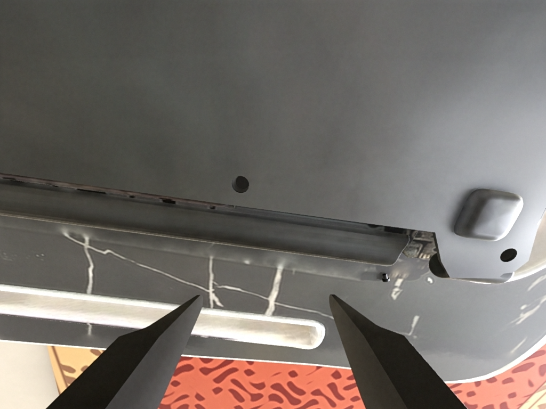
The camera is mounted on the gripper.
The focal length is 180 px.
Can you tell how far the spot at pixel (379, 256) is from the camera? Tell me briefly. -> The spot at pixel (379, 256) sits about 3.6 inches away.
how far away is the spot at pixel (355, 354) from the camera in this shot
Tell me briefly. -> Roughly 2.4 inches.
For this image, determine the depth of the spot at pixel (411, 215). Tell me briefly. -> Looks like 2.6 inches.
